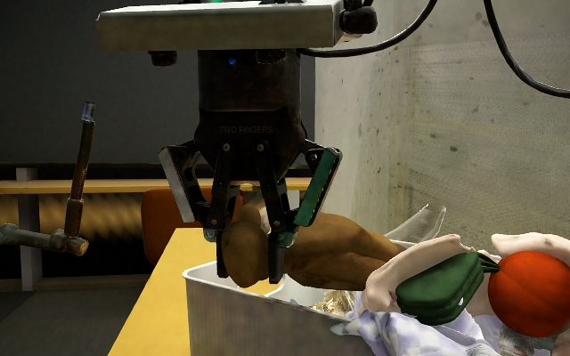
> The spot at [327, 353] and the spot at [297, 108]: which is further from the camera? Return JSON.
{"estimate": "spot at [327, 353]"}
> Does the spot at [569, 319] lie beyond 60cm of the camera? Return JSON.
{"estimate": false}
> What's the depth to the red-green toy at pixel [536, 280], in centimetres? Return JSON.
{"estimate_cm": 36.6}
> Work out how far the spot at [194, 154] is from the camera's viewpoint. I need it in centimetres. Return JSON.
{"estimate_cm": 35.8}
> What's the camera depth reading for the spot at [305, 267], in centimetres? Return JSON.
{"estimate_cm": 39.2}
> Say which is nearer to the lens: the spot at [266, 46] or the spot at [275, 106]. Return JSON.
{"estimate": "spot at [266, 46]"}
> Give the 3D distance separating the spot at [266, 46] and the red-green toy at pixel [536, 280]. I need it in centimetres. Return JSON.
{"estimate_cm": 28.2}
